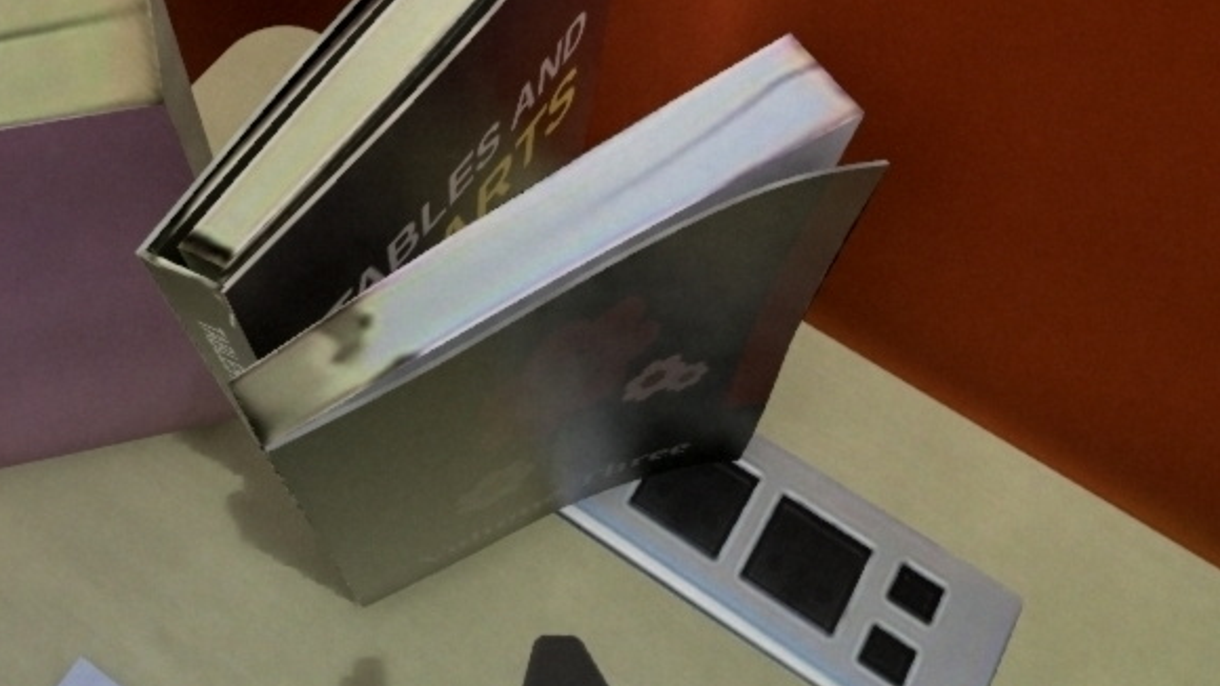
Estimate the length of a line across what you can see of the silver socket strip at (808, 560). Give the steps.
True size ≈ 7.0 cm
Opposite edges: (750, 648), (855, 492)
Size in pixels = √((855 - 750)² + (648 - 492)²) = 188 px
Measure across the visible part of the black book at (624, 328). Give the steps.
True size ≈ 15.0 cm
Opposite edges: (309, 522), (887, 168)
Size in pixels = √((887 - 309)² + (522 - 168)²) = 678 px
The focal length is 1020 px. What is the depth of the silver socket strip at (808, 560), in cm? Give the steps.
Distance = focal length × true size / size in pixels = 1020 × 7.0 / 188 = 38.0 cm
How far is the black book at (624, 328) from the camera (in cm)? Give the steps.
Distance = focal length × true size / size in pixels = 1020 × 15.0 / 678 = 22.6 cm
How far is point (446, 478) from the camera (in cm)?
26.2
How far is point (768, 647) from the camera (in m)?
0.353
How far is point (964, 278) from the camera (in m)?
0.345
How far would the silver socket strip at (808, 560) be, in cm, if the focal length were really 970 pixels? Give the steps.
Distance = focal length × true size / size in pixels = 970 × 7.0 / 188 = 36.1 cm
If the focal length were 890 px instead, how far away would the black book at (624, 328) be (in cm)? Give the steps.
Distance = focal length × true size / size in pixels = 890 × 15.0 / 678 = 19.7 cm
